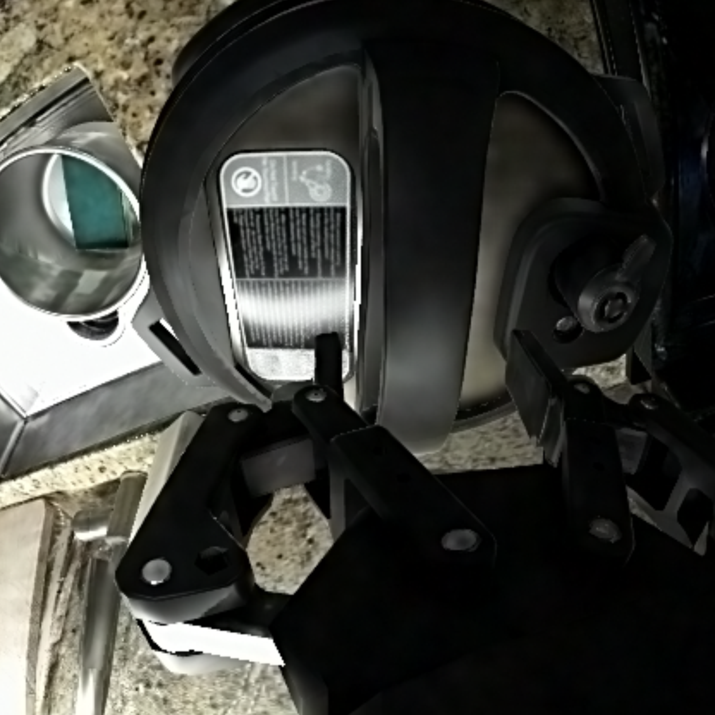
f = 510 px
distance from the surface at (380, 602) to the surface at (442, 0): 18 centimetres
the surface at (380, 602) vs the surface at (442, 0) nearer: the surface at (380, 602)
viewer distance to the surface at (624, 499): 8 centimetres
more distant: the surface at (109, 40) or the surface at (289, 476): the surface at (109, 40)
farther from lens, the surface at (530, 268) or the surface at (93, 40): the surface at (93, 40)
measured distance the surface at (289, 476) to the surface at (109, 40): 38 centimetres
